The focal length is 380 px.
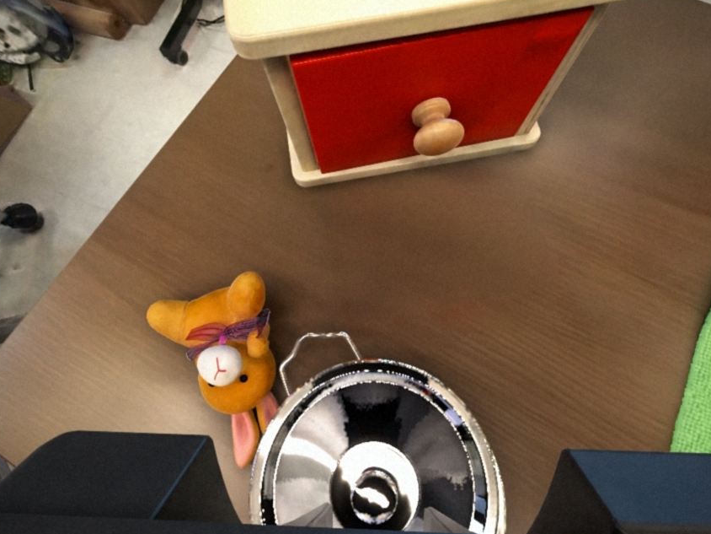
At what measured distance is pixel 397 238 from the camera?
0.214 metres

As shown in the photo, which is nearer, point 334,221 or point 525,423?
point 525,423

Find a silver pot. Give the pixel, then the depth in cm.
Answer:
(285, 363), 17.5 cm

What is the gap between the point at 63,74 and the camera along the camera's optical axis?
3.866ft

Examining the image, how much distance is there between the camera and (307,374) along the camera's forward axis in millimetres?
198

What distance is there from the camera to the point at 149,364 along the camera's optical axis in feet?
0.667

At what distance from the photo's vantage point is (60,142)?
110.8cm

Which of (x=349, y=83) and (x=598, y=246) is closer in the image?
(x=349, y=83)

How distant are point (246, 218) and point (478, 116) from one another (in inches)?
5.49

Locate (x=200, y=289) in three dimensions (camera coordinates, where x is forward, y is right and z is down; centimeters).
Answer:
(21.3, -8.5, 1.2)

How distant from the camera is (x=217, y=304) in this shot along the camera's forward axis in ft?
0.603

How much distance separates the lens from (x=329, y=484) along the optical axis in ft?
0.502

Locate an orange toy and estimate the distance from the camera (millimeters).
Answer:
(226,362), 168 millimeters

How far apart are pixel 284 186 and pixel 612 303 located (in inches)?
7.60

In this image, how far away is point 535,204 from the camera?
21.5cm

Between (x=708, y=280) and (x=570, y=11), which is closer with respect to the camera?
(x=570, y=11)

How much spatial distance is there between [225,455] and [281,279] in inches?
3.54

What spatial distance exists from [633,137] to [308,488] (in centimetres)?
25.9

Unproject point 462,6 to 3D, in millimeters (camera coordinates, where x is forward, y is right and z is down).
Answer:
(120, 35, -86)
